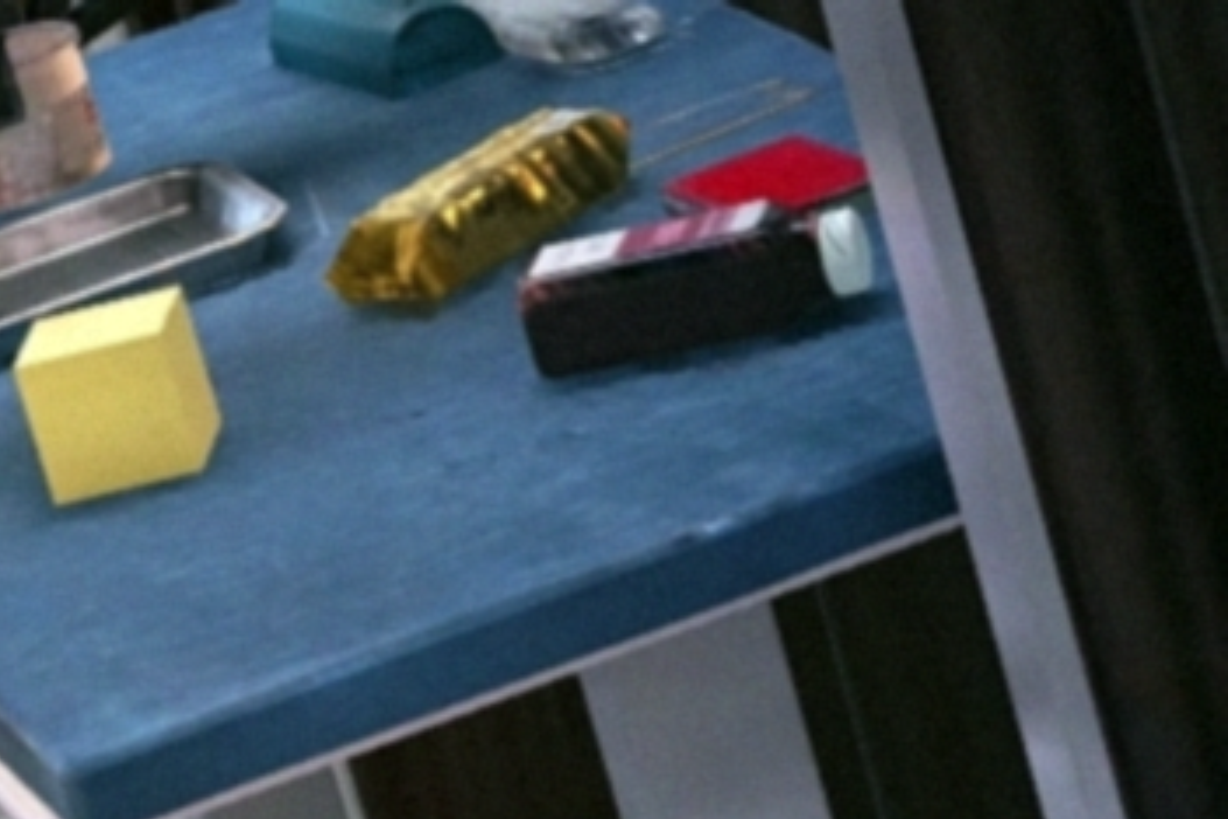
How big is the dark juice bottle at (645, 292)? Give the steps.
True size: about 13.7 cm
Edge pixels: (521, 319), (822, 255)
Apparent size = sqrt((822 - 521)^2 + (319 - 255)^2) = 308 px
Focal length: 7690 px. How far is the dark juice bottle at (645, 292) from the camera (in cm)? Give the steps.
Depth = focal length * true size / apparent size = 7690 * 13.7 / 308 = 342.1 cm
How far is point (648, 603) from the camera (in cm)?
318.0
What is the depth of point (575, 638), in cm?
317.6
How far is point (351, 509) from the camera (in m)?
3.356
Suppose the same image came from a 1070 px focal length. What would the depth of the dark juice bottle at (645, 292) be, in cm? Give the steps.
Depth = focal length * true size / apparent size = 1070 * 13.7 / 308 = 47.6 cm
